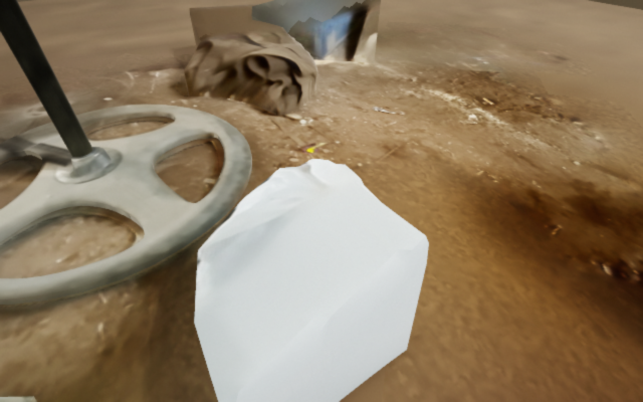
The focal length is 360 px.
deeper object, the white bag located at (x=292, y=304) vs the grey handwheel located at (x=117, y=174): grey handwheel
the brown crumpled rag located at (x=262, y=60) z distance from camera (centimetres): 74.8
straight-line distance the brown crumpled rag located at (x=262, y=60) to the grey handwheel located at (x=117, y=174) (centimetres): 37.8
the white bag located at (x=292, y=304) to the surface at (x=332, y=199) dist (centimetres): 10.4
